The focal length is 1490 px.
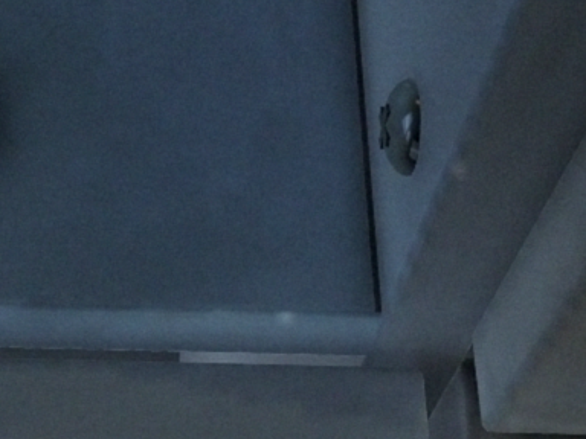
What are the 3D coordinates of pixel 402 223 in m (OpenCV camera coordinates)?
(0.009, 0.000, 0.124)

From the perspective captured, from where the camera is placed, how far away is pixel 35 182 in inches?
5.27

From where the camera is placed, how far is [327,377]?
0.134 meters

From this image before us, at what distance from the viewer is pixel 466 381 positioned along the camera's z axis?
139mm

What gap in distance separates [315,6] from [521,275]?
0.133 ft

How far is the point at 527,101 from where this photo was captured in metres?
0.101

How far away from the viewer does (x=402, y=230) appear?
0.124 meters

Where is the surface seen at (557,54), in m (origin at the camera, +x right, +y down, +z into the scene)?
(0.017, -0.010, 0.096)

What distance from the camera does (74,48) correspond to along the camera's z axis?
0.464 feet

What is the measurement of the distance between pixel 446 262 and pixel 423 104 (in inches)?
0.53

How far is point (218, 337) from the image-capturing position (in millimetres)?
135

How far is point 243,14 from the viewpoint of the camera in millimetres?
146

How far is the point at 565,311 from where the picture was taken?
0.360ft

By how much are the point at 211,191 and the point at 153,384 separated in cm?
1.8

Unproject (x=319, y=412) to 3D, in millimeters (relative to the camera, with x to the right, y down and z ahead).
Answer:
(2, 17, 133)
